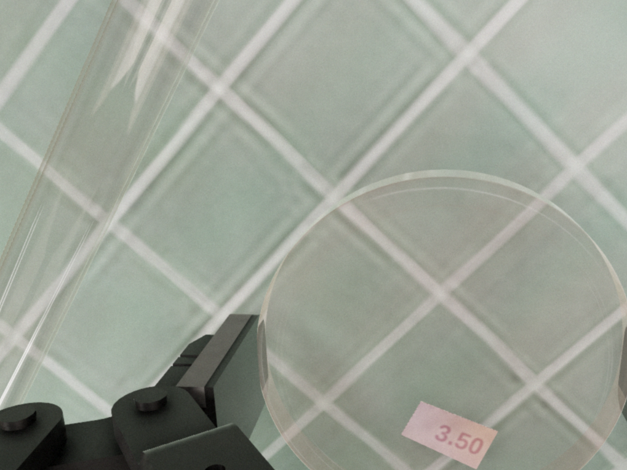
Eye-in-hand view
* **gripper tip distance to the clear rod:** 0.094m.
